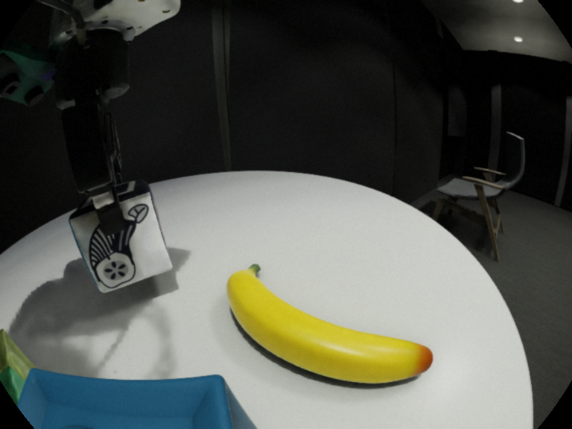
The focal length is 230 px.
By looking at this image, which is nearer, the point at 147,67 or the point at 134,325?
the point at 134,325

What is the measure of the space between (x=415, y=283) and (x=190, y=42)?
107.5cm

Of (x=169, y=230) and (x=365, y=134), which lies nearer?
(x=169, y=230)

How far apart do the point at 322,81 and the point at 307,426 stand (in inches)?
53.95

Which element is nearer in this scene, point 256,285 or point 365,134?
point 256,285

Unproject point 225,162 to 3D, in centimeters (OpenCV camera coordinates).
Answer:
(-27.8, -23.7, 100.2)

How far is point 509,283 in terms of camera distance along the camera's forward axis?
96.5 centimetres

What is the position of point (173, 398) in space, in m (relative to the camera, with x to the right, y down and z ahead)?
(-0.020, 0.032, 0.027)

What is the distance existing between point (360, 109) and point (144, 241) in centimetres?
156.2

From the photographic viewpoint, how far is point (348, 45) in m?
1.16

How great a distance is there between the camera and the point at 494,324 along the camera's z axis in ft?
0.40

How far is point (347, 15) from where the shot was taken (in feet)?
3.53

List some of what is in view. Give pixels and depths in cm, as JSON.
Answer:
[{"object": "block", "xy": [106, 258], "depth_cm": 14.9}, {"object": "armchair", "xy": [488, 197], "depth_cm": 122.4}, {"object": "yellow banana", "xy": [325, 338], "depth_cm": 11.6}]

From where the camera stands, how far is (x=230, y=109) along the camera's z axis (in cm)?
88.6

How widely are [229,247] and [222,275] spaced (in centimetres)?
6.0

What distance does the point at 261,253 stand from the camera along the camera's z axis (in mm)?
269

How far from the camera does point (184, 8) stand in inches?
24.27

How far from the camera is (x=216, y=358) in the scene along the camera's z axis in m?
0.14
